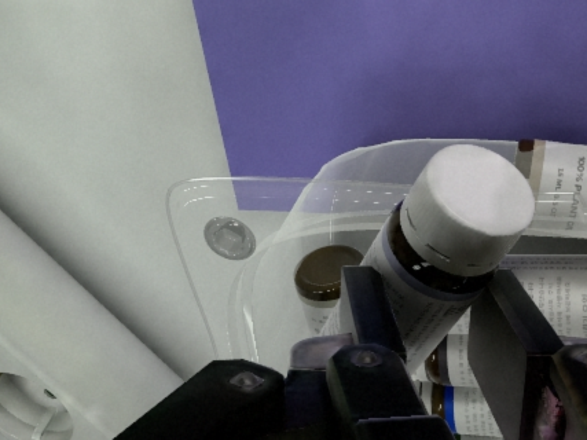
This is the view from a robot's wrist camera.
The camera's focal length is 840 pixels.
### From the camera, how far is the small white bottle at (424, 238)?
A. 0.023m
B. 0.153m
C. 0.082m
D. 0.044m
B.

### How long would a straight line from the small white bottle at (424, 238) to the surface at (512, 114) be?
A. 0.386m
B. 0.185m
C. 0.043m
D. 0.089m
D.

### Tell me if the surface at (158, 83) is farther away than the surface at (228, 387).
A. Yes
B. No
A.

### how far away is the surface at (118, 91) from the surface at (186, 329)
A. 0.048m
B. 0.024m
C. 0.206m
D. 0.100m
D.

### Looking at this photo, what's the depth of the surface at (186, 329)?
A. 0.318m
B. 0.069m
C. 0.148m
A.

### What distance is the surface at (118, 91) from the camera at?
A. 0.262m
B. 0.153m
A.

### 0.1m — is the surface at (512, 114) closer than that to the camera?
A. No
B. Yes
A.

